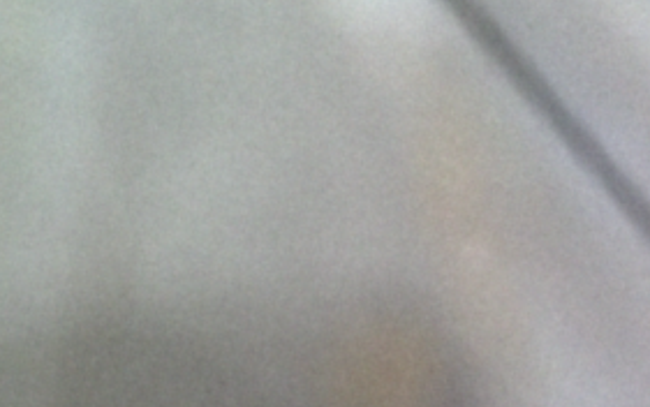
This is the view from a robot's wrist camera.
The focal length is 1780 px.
- the point at (355, 218) distance to camera: 0.22 m.
- viewer distance to the point at (281, 98): 0.22 m.
- measured depth of the point at (200, 58): 0.22 m.
